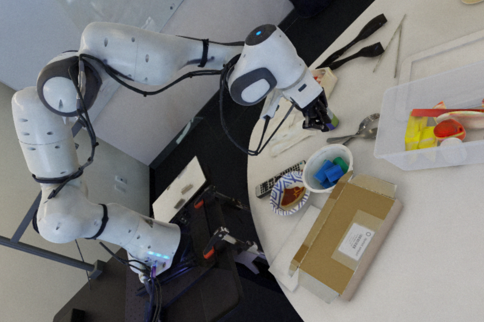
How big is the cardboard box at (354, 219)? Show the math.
True size ≈ 31.6 cm
Edges: (313, 294), (378, 178)
Size in the image = √((378 − 313)² + (294 − 178)²) = 133 px
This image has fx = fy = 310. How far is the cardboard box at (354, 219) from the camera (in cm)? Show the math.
Depth = focal length × true size ÷ size in the image = 310 × 31.6 ÷ 133 = 73.7 cm
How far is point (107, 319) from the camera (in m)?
1.20
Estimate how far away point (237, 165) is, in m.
2.63
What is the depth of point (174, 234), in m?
0.98
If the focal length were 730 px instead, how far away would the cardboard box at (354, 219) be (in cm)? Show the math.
Depth = focal length × true size ÷ size in the image = 730 × 31.6 ÷ 133 = 173.4 cm
